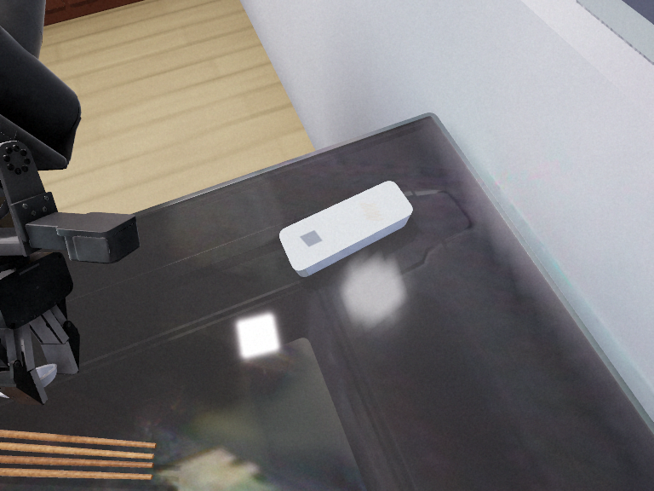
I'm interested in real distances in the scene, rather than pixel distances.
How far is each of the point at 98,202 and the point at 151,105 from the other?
1.789ft

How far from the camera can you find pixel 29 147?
36.3 centimetres

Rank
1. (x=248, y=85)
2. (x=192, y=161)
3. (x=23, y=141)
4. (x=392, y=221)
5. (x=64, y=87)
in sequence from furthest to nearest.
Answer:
(x=248, y=85) → (x=192, y=161) → (x=392, y=221) → (x=64, y=87) → (x=23, y=141)

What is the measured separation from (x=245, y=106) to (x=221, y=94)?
5.86 inches

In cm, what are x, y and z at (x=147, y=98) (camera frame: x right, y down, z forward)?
(-83.0, -68.0, 191.8)

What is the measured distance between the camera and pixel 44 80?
377 mm

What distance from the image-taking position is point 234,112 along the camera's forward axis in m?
1.849

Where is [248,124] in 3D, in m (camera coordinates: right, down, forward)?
(-0.343, -0.525, 1.807)

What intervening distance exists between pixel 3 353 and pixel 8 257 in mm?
84

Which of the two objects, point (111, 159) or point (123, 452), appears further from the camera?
point (111, 159)

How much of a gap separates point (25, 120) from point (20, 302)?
163mm

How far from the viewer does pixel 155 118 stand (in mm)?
1851

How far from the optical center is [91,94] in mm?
1951

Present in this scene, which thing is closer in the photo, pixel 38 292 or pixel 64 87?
pixel 38 292

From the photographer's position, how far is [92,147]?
178.3 cm

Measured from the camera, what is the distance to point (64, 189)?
5.506ft

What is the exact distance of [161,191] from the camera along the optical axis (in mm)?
1651
